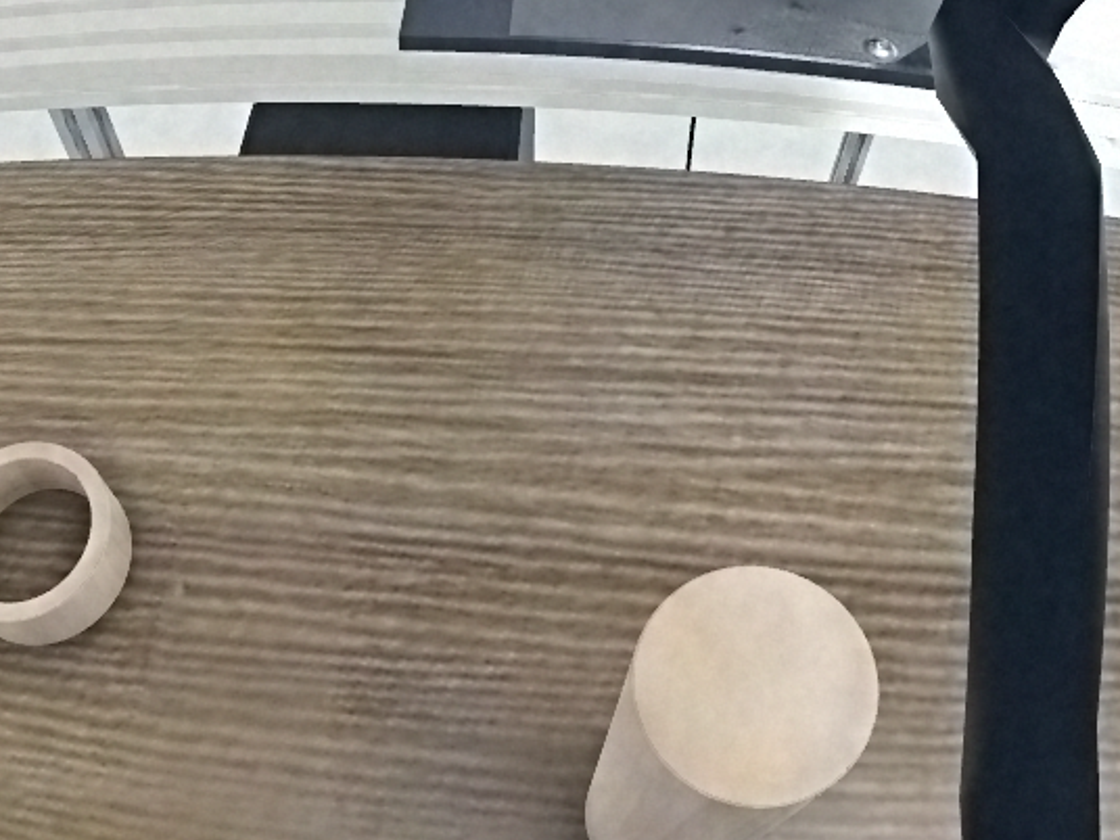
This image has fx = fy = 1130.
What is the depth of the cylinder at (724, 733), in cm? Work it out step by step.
Actual size: about 2.9 cm
Opposite edges: (618, 698), (847, 773)
Size in the image = sqrt((847 - 618)^2 + (773 - 698)^2) = 241 px
Depth = focal length * actual size / size in the image = 1130 * 2.9 / 241 = 13.6 cm
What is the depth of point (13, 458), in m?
0.226
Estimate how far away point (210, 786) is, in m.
0.212
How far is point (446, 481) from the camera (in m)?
0.241
